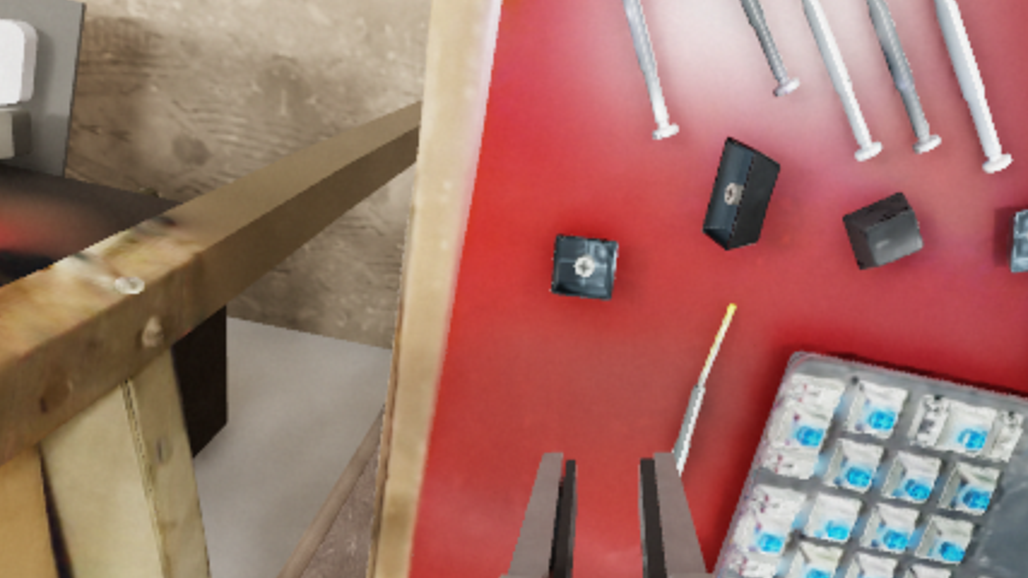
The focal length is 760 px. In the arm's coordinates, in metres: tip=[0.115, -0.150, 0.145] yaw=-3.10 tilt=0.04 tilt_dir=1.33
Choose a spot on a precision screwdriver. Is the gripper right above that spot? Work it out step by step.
Precision screwdriver: pixel (696, 391)
Spot straight below the gripper: (612, 328)
Offset right in the image ≈ 0.027 m
Offset up in the image ≈ -0.019 m
Image right, in the arm's axes = (cos(yaw), sin(yaw)) = (cos(-3.10), sin(-3.10)) = (-0.999, -0.042)
Image up, in the arm's axes = (-sin(yaw), cos(yaw)) = (0.042, -0.999)
Move = offset right · image right + offset up · image up = 0.027 · (-0.999, -0.042) + (-0.019) · (0.042, -0.999) = (-0.028, 0.018) m
Goal = tip + move = (0.115, -0.150) + (-0.028, 0.018) = (0.087, -0.132) m
Length of the move = √((-0.028)² + 0.018²) = 0.033 m
Lined up (within 0.02 m)? 0.033 ≥ 0.02, so no
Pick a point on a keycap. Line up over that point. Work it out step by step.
Keycap: pixel (894, 237)
Spot straight below the gripper: (612, 328)
Offset right in the image ≈ 0.079 m
Offset up in the image ≈ 0.032 m
Image right, in the arm's axes = (cos(yaw), sin(yaw)) = (cos(-3.10), sin(-3.10)) = (-0.999, -0.042)
Image up, in the arm's axes = (-sin(yaw), cos(yaw)) = (0.042, -0.999)
Move = offset right · image right + offset up · image up = 0.079 · (-0.999, -0.042) + 0.032 · (0.042, -0.999) = (-0.078, -0.035) m
Goal = tip + move = (0.115, -0.150) + (-0.078, -0.035) = (0.037, -0.185) m
Length of the move = √((-0.078)² + (-0.035)²) = 0.085 m
Lined up before moving (within 0.02 m)? 0.085 ≥ 0.02, so no
